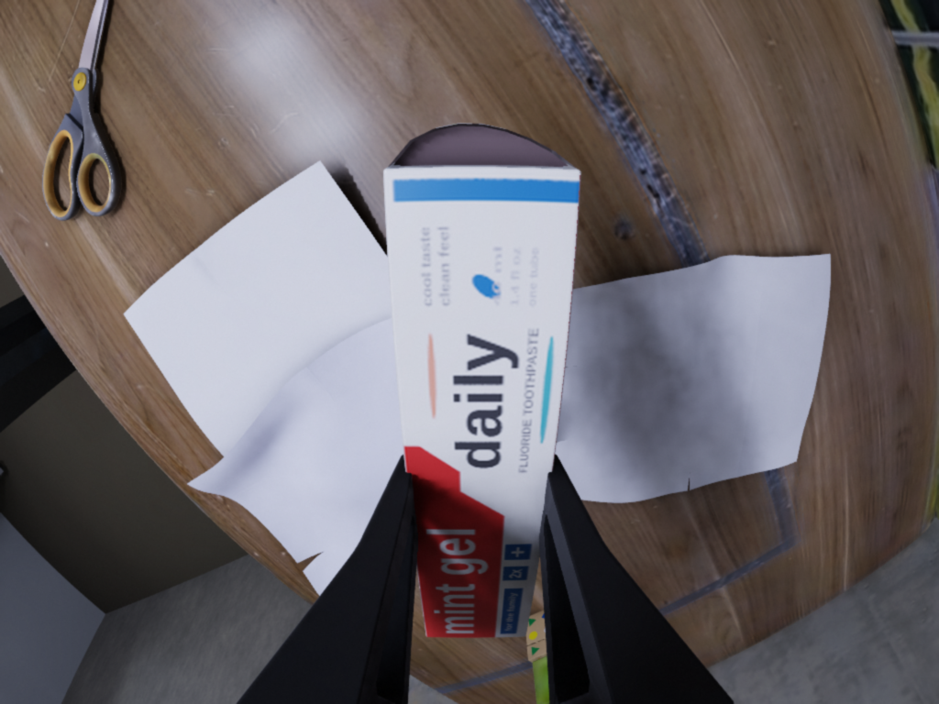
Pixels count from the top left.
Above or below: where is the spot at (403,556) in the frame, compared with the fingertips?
below
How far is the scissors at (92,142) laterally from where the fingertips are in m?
left: 0.273 m
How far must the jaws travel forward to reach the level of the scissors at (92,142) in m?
~0.218 m
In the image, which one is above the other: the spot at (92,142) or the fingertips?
the spot at (92,142)
